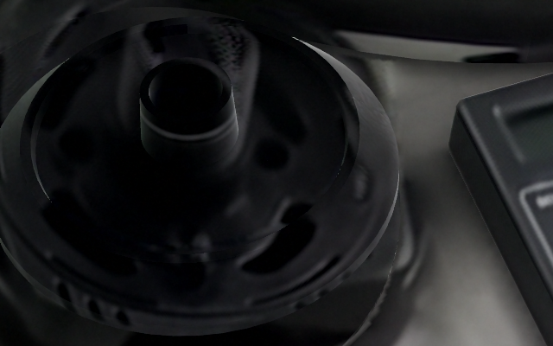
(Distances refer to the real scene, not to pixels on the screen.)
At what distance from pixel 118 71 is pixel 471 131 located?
0.102m

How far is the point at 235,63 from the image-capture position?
1.836 feet

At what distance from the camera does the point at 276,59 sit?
561mm

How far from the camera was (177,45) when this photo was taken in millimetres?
566

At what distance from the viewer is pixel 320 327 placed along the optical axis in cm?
53.6

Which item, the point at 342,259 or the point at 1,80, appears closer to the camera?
the point at 342,259

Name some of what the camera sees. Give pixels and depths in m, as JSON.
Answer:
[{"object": "black plastic motor cover", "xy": [187, 172], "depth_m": 0.529}]

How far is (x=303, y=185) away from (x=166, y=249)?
4.2 cm

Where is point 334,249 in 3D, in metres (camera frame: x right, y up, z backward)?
(0.016, -0.020, -0.518)

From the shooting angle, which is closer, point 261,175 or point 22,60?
point 261,175

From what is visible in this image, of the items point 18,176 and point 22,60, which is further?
point 22,60

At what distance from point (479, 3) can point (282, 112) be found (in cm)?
7.3

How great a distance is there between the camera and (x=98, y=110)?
1.799 feet

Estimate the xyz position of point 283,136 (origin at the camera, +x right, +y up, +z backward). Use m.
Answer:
(0.002, 0.010, -0.539)

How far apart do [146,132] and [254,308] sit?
0.058m

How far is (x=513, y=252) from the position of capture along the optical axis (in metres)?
0.543

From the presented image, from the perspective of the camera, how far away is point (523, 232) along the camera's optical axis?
0.534 m

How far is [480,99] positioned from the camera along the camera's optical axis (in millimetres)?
558
